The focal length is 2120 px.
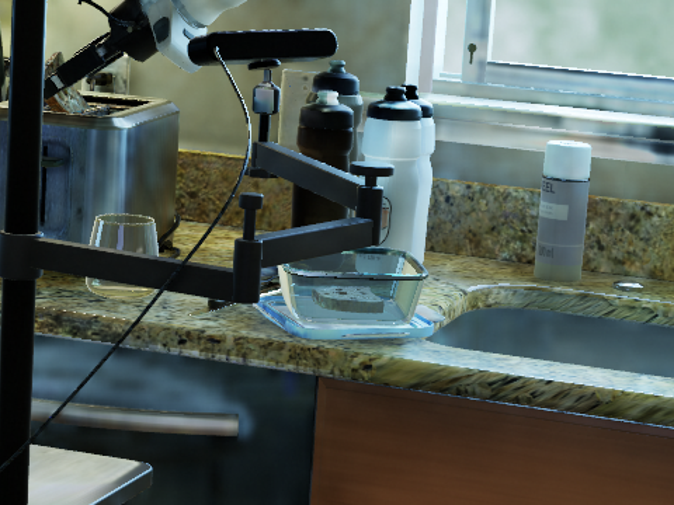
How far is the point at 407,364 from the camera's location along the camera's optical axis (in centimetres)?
222.4

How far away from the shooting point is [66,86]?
2565 millimetres

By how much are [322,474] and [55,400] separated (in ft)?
1.11

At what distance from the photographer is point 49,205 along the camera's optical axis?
2.50 meters

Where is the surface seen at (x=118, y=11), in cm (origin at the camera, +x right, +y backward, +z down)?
(-26.2, -254.2, -28.9)

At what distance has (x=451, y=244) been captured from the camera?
285.0cm

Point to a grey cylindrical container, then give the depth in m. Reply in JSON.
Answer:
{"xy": [562, 233], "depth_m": 2.695}

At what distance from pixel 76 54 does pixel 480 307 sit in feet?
1.94

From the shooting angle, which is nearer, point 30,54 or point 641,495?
point 30,54

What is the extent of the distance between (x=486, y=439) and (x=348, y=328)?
0.20m

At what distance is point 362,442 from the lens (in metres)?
2.28

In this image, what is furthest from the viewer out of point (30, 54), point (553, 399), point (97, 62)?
point (97, 62)

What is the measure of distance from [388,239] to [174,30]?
38.4 cm

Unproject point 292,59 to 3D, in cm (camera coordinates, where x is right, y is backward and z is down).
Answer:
(-4.5, -216.2, -19.7)

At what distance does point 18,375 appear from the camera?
1864 millimetres

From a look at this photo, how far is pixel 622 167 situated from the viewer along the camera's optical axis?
109.50 inches

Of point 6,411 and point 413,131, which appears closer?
point 6,411

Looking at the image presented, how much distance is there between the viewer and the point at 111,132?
8.125ft
